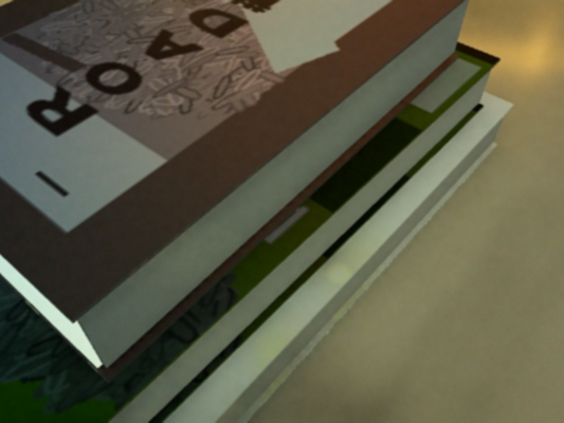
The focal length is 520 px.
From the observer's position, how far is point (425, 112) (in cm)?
23.2

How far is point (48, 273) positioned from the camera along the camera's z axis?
0.430ft

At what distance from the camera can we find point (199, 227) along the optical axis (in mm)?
151

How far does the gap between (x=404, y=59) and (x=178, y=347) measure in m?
0.141

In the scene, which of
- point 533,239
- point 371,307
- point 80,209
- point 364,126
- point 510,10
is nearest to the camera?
point 80,209

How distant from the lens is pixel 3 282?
0.172m

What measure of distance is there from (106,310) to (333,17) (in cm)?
14.8

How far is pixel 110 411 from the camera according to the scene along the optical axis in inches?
5.69

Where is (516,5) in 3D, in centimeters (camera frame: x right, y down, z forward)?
(18.6, -16.3, 41.7)

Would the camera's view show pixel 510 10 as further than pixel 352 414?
Yes

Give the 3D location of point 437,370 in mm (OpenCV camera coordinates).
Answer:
(64, 66, 217)

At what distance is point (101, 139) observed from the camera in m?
0.165

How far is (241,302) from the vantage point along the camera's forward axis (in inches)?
6.95

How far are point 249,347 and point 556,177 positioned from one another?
204 millimetres

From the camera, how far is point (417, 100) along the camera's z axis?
0.779 ft

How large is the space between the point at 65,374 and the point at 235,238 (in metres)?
0.065
